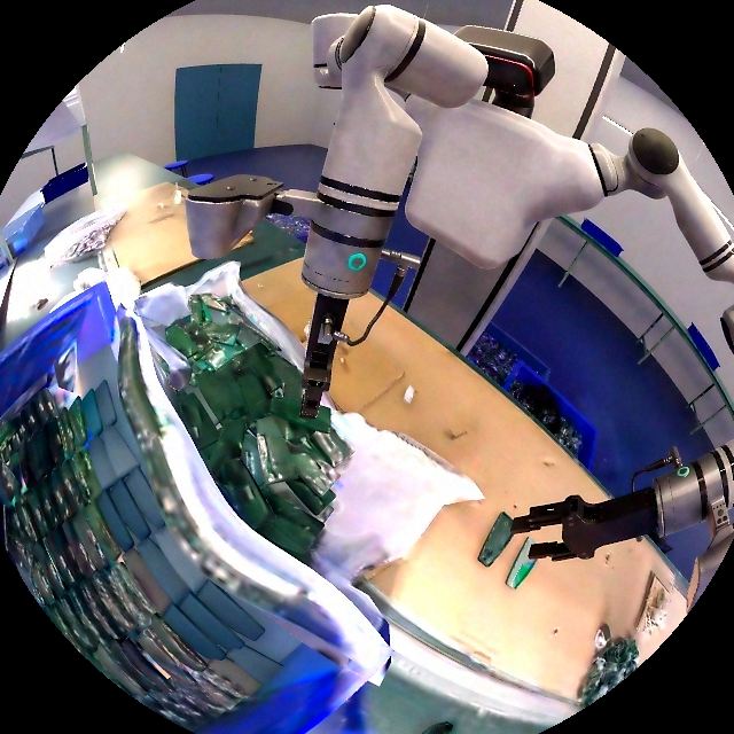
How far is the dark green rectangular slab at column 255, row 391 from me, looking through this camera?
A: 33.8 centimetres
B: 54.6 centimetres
A
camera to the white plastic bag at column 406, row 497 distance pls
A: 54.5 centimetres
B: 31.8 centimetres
B
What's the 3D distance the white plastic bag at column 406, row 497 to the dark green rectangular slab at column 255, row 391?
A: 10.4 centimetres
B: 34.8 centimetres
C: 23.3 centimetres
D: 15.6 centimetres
C
